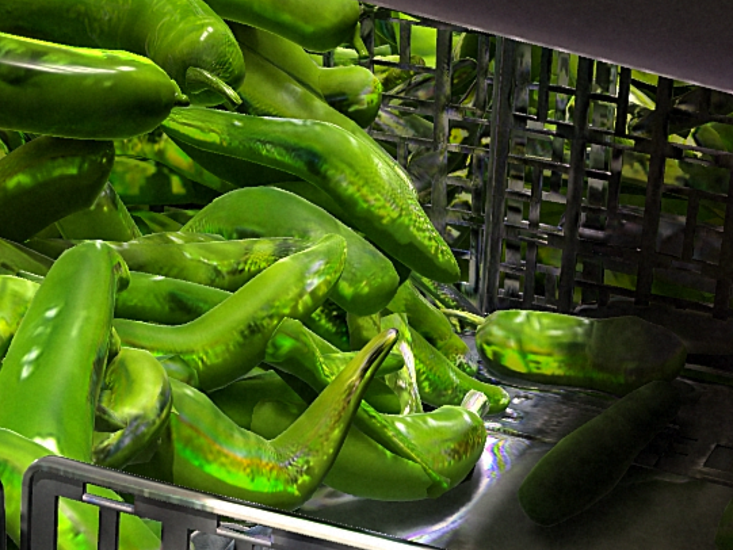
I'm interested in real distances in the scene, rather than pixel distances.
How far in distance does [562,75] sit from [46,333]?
0.41 m

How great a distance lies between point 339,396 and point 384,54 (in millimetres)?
411

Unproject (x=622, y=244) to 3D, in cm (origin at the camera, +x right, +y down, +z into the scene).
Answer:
(13.6, -1.6, 117.6)

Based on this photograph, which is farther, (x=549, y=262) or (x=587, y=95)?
(x=549, y=262)

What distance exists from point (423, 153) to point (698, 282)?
0.540ft

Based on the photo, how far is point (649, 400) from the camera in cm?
110.2

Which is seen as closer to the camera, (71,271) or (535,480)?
(71,271)

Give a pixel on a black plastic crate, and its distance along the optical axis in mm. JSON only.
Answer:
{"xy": [603, 182], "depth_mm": 1171}

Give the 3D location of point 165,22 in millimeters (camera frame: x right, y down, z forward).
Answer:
(-89, -113, 987)

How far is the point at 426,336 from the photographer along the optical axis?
1121 mm

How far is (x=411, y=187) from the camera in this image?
1.10m

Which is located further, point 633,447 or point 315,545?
point 633,447

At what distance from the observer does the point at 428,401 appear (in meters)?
1.11

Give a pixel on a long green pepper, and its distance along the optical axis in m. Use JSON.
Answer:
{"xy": [128, 90], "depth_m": 0.912}

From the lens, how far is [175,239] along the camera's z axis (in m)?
1.01

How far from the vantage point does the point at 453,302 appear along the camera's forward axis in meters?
1.21

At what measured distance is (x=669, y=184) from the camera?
115.2 cm

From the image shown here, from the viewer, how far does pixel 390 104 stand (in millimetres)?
1205

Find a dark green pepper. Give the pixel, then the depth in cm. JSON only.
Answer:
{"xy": [591, 451], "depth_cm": 102.6}

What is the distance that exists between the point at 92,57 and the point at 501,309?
37.4cm
